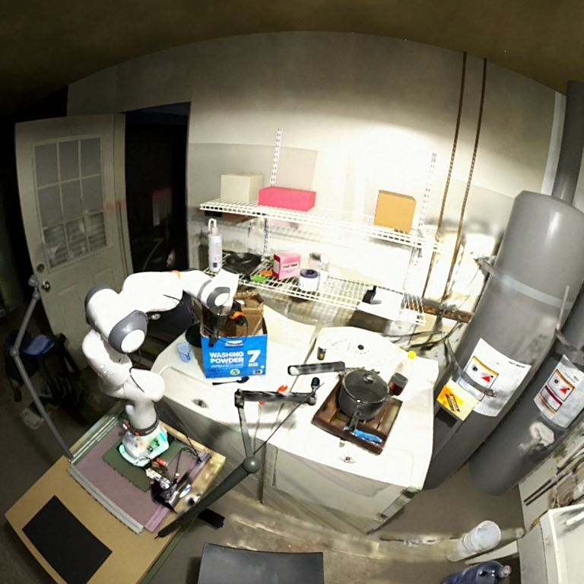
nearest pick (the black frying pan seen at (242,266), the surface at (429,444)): surface at (429,444)
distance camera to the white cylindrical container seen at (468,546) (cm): 94
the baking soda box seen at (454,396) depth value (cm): 114
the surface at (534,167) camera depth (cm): 103
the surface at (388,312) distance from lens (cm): 132
